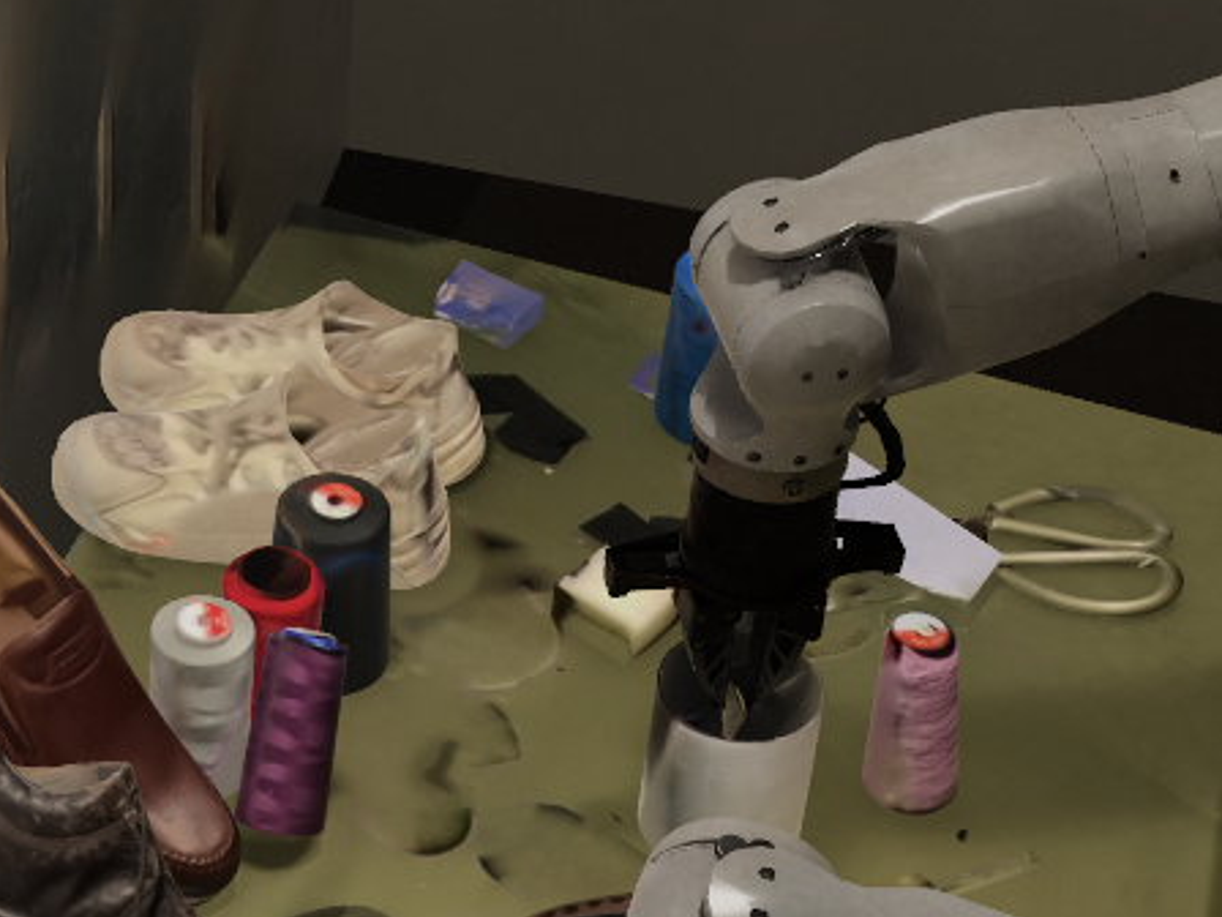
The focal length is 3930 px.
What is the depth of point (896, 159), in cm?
181.2
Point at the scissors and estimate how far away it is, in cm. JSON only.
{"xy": [1163, 528], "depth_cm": 223.0}
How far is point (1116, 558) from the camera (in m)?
2.21
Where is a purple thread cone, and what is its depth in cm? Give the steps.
Position in the image: (304, 664)
Opposite edges: (277, 834), (304, 630)
Size in the image = sqrt((304 - 277)^2 + (834 - 630)^2) = 206 px
Physical size ≈ 10.5 cm
Distance from the camera = focal length * physical size / size in the image = 3930 * 10.5 / 206 = 200.3 cm
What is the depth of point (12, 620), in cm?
203.4
